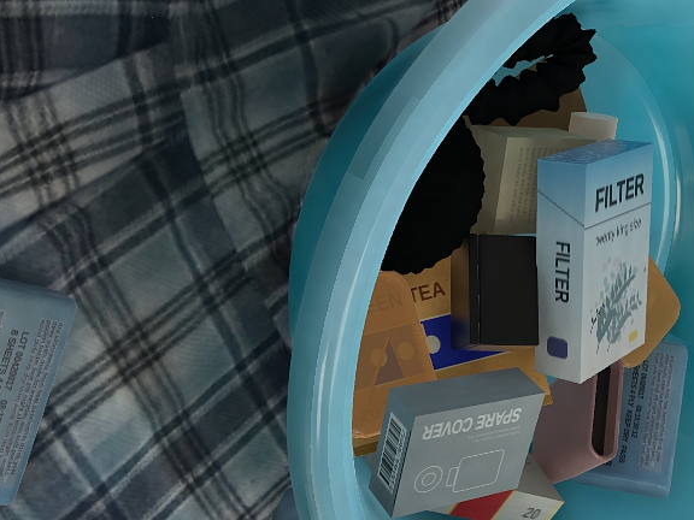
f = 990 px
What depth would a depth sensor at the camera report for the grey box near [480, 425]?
37.2 centimetres
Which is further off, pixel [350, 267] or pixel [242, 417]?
Pixel [242, 417]
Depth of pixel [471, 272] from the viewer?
38.3 centimetres
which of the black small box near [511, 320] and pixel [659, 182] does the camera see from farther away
Pixel [659, 182]
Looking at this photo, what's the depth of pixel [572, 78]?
39.9 centimetres
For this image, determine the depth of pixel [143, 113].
35.9 centimetres
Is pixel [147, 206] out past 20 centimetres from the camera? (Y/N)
Y
